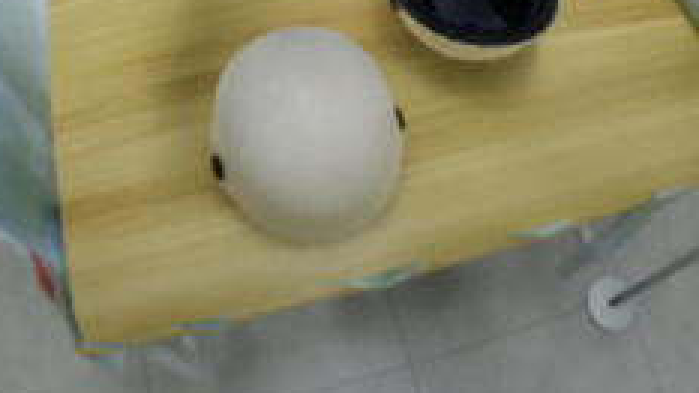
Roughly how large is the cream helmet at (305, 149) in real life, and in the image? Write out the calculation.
Physical span ≈ 23.8 cm
Endpoints: (295, 239), (319, 27)
Span in pixels = √((319 - 295)² + (239 - 27)²) = 213 px
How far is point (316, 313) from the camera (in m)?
1.416
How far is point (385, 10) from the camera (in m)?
0.844
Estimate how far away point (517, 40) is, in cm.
67.9
